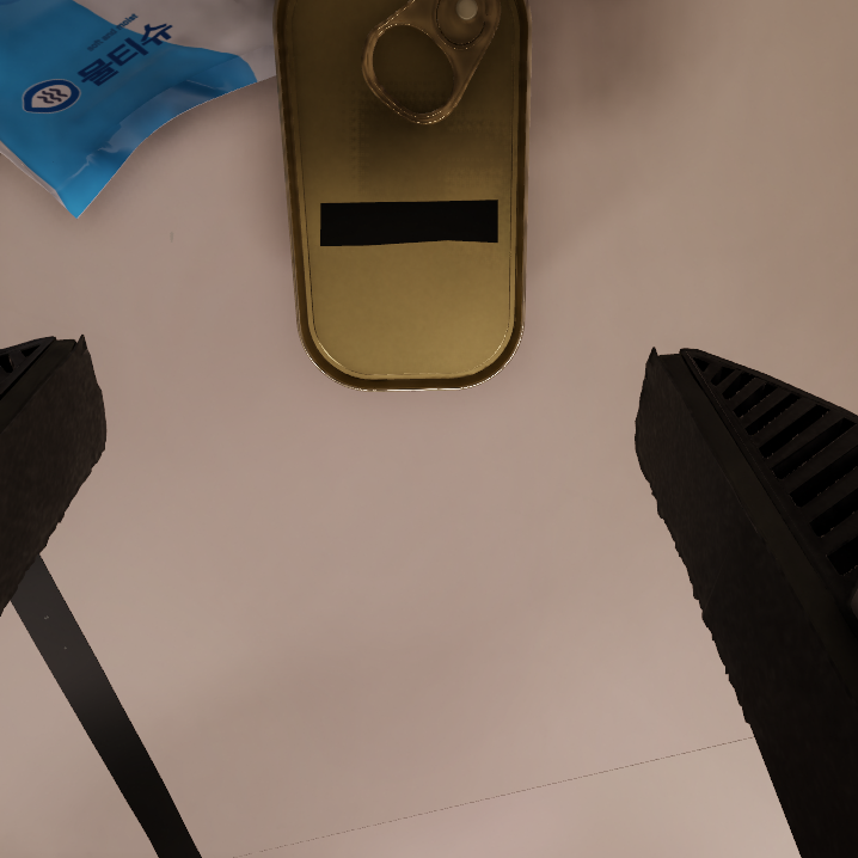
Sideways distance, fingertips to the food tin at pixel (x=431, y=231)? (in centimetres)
right: 1.1 cm
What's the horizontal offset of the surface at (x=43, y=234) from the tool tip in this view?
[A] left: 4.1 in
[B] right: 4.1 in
[A]
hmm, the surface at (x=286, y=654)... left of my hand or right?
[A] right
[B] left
[B]
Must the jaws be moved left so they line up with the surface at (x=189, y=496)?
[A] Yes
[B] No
[A]
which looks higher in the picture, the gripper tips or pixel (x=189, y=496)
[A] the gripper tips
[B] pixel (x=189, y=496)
[A]
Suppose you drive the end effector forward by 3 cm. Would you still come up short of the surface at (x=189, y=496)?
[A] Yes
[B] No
[A]
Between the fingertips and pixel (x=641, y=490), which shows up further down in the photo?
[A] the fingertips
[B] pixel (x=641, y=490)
[B]
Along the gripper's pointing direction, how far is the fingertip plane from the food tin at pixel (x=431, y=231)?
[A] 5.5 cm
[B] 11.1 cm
[A]
